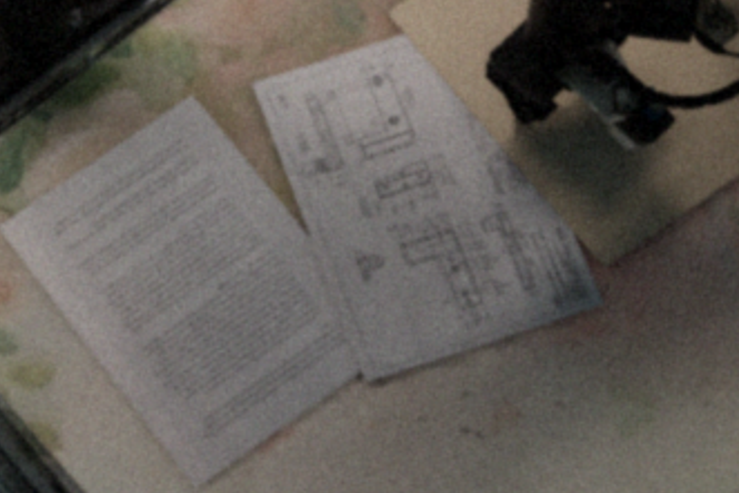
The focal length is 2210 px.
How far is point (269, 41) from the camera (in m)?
1.969
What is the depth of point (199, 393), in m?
1.857
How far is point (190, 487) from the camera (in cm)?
183.3
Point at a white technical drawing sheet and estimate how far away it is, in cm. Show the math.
Pixel: (396, 121)
Edges: (311, 238), (513, 161)
Size in pixels = sqrt((513 - 311)^2 + (238 - 161)^2) = 216 px
True size ≈ 18.7 cm
Depth = focal length * true size / size in pixels = 2210 * 18.7 / 216 = 191.3 cm
